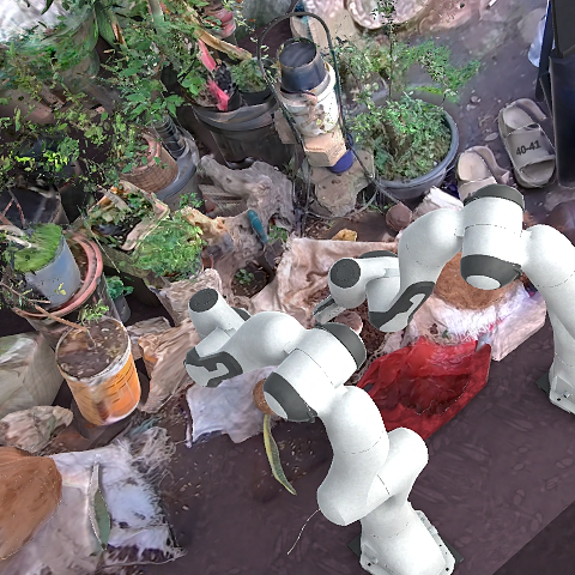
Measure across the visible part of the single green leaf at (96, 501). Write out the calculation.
True size ≈ 19.9 cm
Edges: (92, 470), (104, 549)
Apparent size = √((104 − 92)² + (549 − 470)²) = 80 px
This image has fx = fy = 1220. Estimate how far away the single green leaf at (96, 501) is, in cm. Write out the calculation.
Depth = focal length × true size ÷ apparent size = 1220 × 19.9 ÷ 80 = 303.5 cm
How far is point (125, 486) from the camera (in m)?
3.008
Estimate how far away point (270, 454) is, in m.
3.002
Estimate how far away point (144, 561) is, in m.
2.910
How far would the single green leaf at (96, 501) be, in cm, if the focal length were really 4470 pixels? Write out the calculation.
Depth = focal length × true size ÷ apparent size = 4470 × 19.9 ÷ 80 = 1111.9 cm
